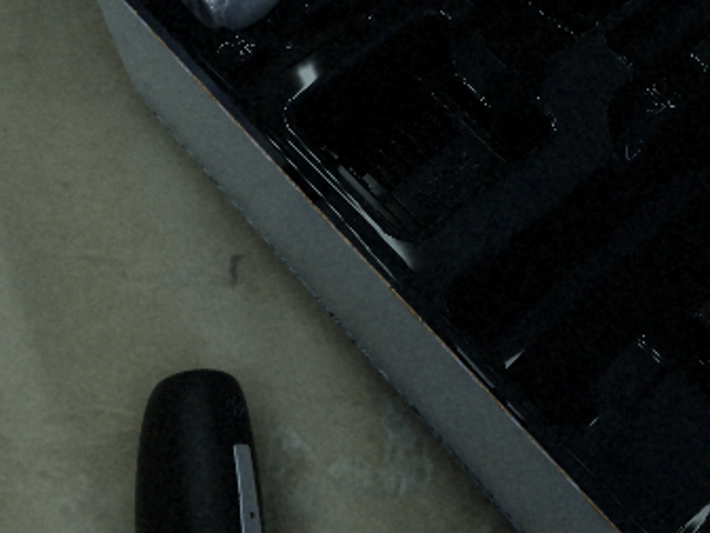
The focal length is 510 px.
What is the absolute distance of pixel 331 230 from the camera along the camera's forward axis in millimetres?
134

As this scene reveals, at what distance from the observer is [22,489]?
14.8 cm

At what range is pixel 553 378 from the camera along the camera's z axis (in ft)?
0.536

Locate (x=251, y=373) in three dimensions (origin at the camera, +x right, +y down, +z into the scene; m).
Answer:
(-0.038, 0.039, 0.174)

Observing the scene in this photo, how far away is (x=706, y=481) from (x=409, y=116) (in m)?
0.134

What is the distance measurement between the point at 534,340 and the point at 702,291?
4.7cm

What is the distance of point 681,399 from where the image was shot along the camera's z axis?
0.153 meters

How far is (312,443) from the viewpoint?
16.7cm

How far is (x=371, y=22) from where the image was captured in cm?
17.0

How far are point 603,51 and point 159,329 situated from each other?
170 mm

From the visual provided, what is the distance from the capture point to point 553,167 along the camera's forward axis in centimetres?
15.8

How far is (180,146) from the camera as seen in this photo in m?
0.207

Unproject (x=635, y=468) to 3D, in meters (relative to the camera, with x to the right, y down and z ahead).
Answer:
(0.073, 0.055, 0.142)

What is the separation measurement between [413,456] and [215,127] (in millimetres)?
123

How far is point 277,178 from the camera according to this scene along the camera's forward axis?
0.467 feet

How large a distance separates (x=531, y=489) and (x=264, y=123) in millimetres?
123

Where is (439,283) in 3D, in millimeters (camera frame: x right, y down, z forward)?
(20, 6, 138)
